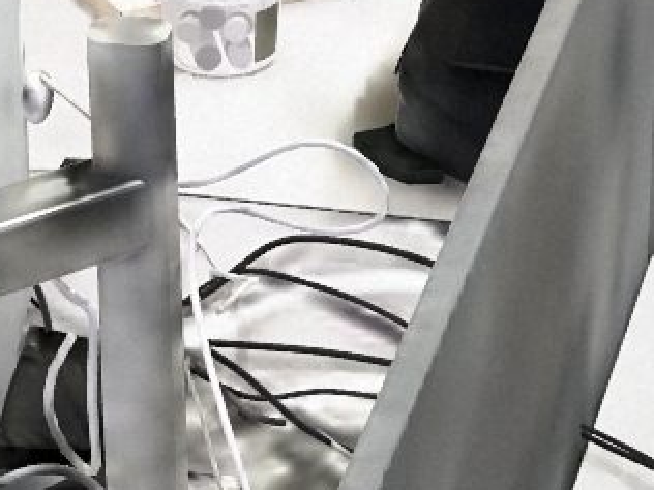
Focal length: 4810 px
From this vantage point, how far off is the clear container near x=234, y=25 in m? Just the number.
4.13
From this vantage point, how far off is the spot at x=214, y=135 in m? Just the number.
4.06
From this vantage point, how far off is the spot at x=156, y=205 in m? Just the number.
3.30
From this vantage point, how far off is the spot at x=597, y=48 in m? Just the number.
3.47
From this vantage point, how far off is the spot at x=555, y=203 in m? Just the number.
3.34
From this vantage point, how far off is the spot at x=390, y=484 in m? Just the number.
2.80
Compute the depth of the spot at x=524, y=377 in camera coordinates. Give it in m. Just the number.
3.28
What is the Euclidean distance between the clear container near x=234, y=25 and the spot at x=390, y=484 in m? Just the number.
1.37
